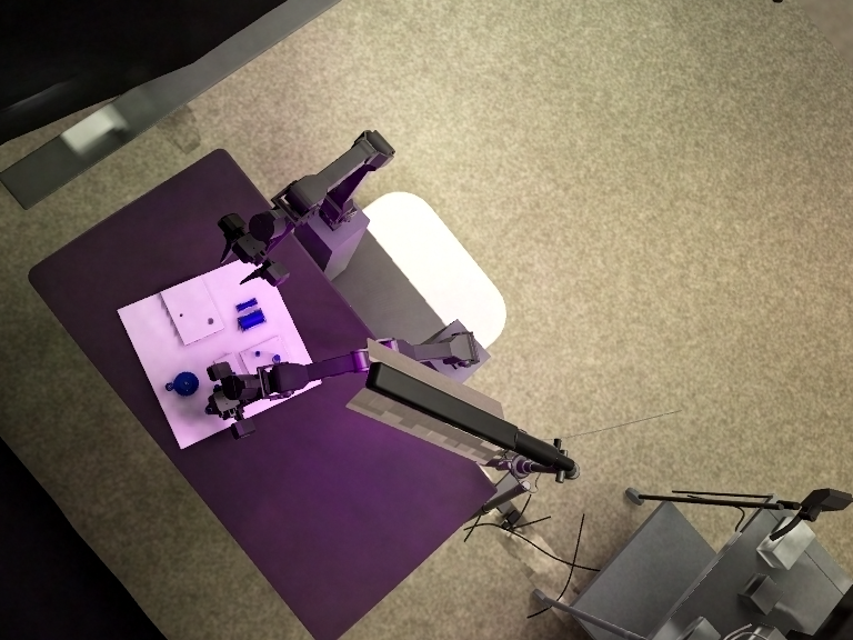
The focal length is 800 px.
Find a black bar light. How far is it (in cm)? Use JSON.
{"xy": [411, 376], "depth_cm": 147.3}
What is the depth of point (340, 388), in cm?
209.3
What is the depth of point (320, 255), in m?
2.277
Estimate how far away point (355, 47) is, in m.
3.203
